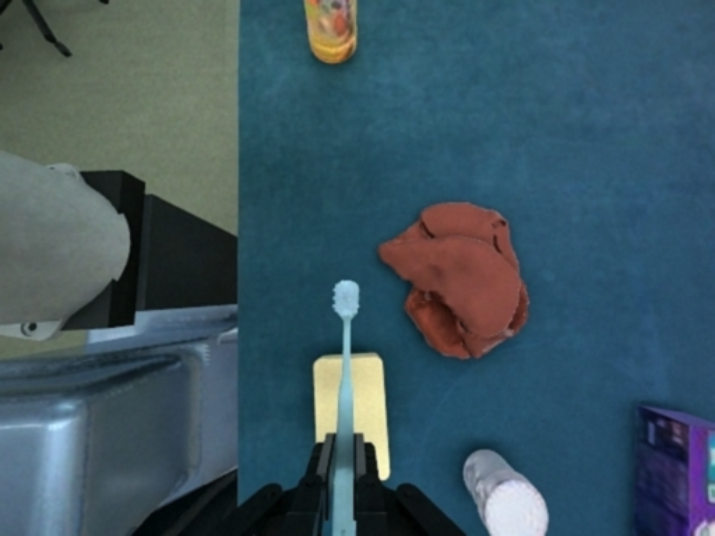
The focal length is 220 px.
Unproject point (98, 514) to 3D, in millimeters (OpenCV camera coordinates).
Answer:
(-280, 266, 240)

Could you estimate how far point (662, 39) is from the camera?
1.011 feet

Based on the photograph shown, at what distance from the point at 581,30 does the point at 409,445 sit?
583mm

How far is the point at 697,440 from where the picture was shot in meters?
0.206

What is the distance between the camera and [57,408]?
0.227 meters

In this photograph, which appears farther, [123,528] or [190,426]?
[190,426]

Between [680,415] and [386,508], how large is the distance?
357mm

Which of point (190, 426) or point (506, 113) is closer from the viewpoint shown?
point (506, 113)

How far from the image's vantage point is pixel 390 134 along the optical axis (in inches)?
11.15

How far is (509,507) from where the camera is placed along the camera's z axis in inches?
7.48

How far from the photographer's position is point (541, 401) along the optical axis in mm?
246

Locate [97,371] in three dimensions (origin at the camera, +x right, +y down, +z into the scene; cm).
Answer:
(-35.1, 14.0, 30.0)

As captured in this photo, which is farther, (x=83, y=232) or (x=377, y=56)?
(x=377, y=56)

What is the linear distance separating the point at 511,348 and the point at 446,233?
150 millimetres

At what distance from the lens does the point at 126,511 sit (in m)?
0.268

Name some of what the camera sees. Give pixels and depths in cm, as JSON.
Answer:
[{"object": "small white jar", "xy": [482, 459], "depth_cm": 22.4}, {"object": "reddish-brown cloth", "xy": [465, 260], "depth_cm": 23.6}, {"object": "toothbrush", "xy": [344, 465], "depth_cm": 14.4}]

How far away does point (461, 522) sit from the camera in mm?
230

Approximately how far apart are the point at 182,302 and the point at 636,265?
1.911ft
